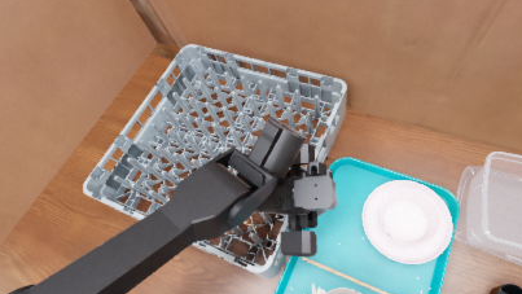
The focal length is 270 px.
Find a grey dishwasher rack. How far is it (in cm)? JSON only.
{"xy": [192, 57], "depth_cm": 79.7}
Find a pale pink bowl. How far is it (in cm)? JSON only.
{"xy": [407, 211], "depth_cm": 60.3}
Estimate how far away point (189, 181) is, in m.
0.288
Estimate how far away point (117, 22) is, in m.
0.793
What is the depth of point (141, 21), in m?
0.861
